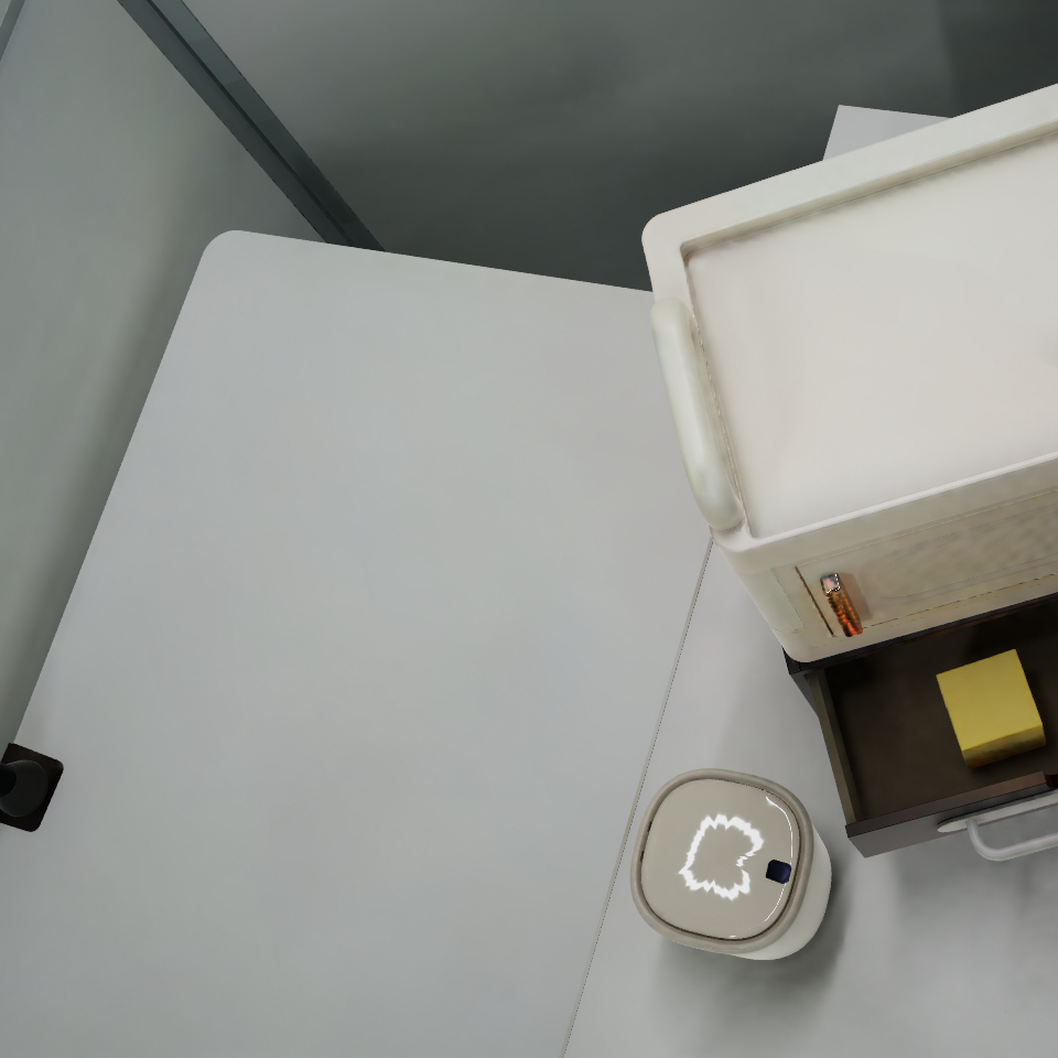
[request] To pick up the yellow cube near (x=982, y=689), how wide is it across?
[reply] 0.2 ft.
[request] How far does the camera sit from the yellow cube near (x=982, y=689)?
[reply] 4.4 ft.
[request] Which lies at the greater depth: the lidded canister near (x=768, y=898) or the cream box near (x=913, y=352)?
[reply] The lidded canister.
